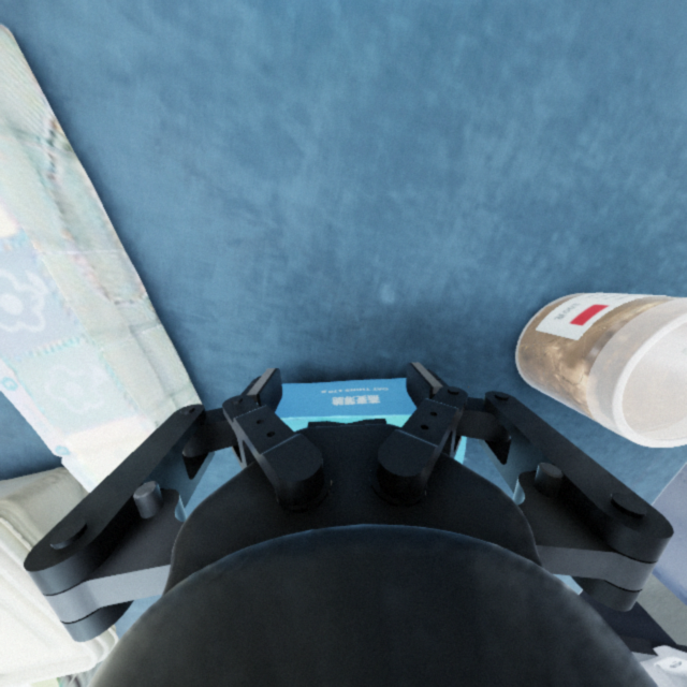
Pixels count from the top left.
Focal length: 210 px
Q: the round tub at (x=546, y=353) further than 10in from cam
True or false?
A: false
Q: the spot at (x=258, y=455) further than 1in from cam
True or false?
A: true
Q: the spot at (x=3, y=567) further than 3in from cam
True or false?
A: true
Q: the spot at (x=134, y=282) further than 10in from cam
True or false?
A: false
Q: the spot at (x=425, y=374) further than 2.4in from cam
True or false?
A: true
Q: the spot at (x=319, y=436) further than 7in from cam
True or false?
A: false
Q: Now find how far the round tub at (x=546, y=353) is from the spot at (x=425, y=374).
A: 3.8in
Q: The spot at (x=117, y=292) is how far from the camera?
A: 5.4in
